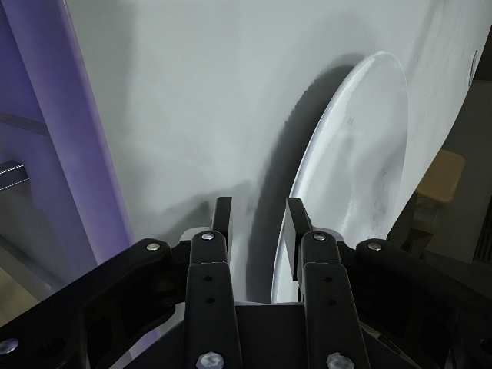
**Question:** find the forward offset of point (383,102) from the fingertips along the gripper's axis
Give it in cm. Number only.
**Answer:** 16.9

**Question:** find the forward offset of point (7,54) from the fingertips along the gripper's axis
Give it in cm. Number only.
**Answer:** 2.0

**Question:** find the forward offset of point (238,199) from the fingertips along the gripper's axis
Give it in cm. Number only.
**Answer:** 2.4

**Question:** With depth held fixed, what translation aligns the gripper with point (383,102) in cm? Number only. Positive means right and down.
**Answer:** (12.0, -3.1)

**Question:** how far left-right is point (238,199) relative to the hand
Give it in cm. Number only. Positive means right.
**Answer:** -1.0

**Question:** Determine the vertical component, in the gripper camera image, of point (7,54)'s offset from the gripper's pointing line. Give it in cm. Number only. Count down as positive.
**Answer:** -7.3

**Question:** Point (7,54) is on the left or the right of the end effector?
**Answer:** left

